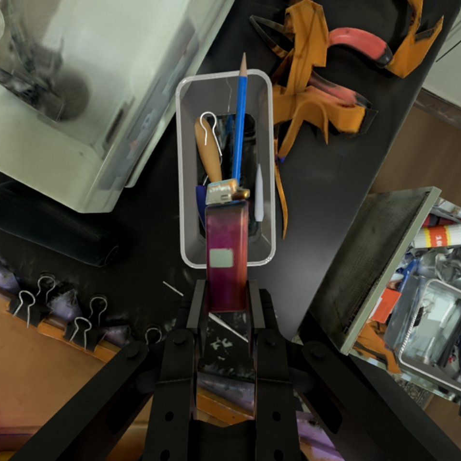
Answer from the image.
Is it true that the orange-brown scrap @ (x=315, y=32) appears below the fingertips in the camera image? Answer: no
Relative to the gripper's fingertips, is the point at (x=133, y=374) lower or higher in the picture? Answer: lower
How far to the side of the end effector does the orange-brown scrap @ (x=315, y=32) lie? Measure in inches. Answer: right: 3.1
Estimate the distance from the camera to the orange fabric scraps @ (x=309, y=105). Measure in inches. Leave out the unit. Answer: 8.6
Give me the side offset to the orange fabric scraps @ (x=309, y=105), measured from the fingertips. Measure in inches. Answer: right: 3.1
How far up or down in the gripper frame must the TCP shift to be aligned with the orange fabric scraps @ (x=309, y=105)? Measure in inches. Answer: up: 4.2
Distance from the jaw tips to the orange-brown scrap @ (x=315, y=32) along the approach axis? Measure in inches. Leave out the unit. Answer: 6.2
